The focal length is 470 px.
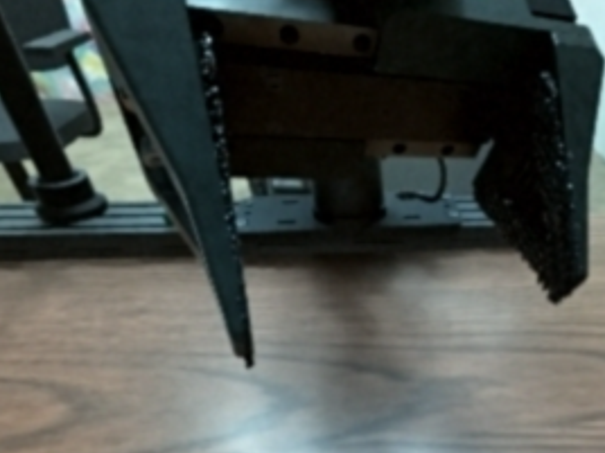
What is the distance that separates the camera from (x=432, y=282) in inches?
15.12

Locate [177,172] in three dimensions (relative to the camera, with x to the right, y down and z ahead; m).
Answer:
(-0.023, -0.009, 0.120)

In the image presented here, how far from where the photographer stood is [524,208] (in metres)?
0.156

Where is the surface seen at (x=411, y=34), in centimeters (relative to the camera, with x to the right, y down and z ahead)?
(3.5, -5.1, 14.7)

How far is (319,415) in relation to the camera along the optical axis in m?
0.276

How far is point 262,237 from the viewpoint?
43.6 centimetres

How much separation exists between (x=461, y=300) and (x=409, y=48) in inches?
9.93

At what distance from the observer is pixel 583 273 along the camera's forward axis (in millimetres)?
122

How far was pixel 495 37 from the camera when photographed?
14.7 centimetres

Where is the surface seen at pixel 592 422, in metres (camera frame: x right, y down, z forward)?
(0.174, 0.116, 0.230)

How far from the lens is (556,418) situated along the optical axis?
0.782 feet

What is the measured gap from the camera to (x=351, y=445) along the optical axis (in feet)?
0.825

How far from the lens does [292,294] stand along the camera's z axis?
0.395 m
